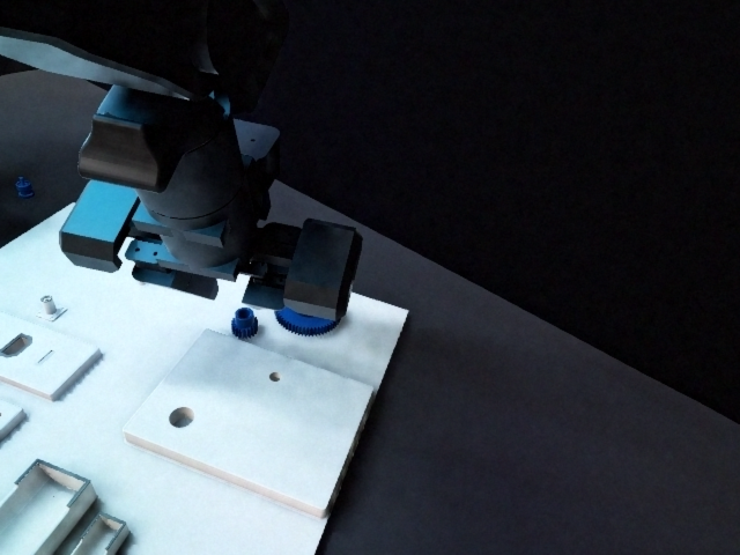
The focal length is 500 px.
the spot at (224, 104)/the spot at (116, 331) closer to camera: the spot at (224, 104)
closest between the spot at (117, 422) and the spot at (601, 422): the spot at (117, 422)
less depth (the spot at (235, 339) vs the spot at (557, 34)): the spot at (235, 339)
